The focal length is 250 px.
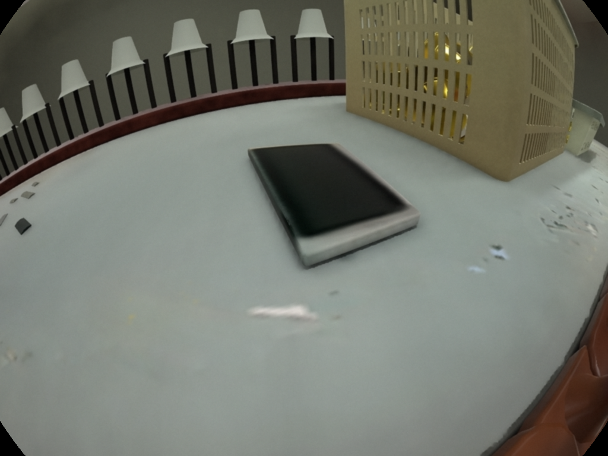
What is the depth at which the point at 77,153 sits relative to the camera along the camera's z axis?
379 mm

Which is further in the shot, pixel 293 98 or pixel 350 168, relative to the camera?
pixel 293 98

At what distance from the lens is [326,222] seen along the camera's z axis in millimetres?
126

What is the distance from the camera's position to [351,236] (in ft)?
0.385

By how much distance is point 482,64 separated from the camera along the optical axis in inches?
5.93

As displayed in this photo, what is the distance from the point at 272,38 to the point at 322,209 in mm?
554

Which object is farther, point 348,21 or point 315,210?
point 348,21

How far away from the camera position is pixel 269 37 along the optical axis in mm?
442

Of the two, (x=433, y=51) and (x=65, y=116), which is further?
(x=65, y=116)

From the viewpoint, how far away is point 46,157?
13.38 inches

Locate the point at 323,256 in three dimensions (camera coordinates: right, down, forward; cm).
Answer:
(0.9, 1.3, 11.5)

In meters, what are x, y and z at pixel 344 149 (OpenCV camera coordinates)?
(0.035, -0.068, 0.206)

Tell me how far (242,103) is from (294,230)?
1.494ft

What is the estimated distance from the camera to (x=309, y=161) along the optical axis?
7.38 inches

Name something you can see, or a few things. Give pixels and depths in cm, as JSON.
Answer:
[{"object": "beige crate", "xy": [503, 92], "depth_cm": 14.6}, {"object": "black phone", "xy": [336, 192], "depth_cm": 14.9}, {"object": "white crate", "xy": [572, 143], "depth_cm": 31.5}]

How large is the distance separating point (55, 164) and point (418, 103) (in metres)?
0.731

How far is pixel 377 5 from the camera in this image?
0.719 ft
